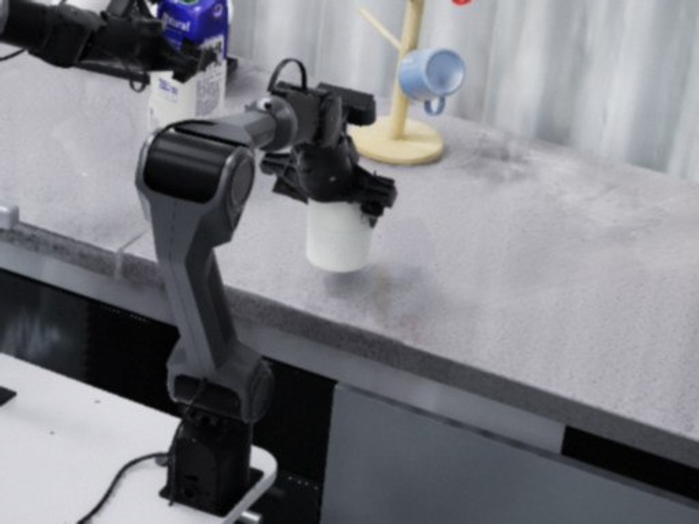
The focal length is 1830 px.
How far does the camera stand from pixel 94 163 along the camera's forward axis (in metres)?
2.386

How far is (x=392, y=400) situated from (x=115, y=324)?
374 mm

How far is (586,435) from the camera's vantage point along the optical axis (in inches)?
79.95

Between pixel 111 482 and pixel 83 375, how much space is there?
40.1 centimetres

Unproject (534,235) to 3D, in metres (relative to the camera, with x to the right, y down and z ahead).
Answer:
(0.235, -0.034, 2.323)

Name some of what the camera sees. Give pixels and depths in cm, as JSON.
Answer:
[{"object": "blue cup", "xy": [438, 79], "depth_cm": 238.0}]

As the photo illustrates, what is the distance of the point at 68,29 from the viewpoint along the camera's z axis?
2.125 m

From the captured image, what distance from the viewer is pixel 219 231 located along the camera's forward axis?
5.536 feet

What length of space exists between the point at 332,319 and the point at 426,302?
124 mm

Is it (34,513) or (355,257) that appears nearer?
(34,513)

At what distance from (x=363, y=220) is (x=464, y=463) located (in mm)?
302

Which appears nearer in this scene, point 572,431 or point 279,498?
point 572,431

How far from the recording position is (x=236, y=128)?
1.723 m

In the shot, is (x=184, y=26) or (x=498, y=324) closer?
(x=498, y=324)

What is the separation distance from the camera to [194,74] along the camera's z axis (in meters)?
2.269

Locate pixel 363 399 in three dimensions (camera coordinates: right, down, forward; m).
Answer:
(0.017, 0.160, 2.127)

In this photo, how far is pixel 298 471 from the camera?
7.303 feet

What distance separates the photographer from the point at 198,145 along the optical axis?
5.510 feet
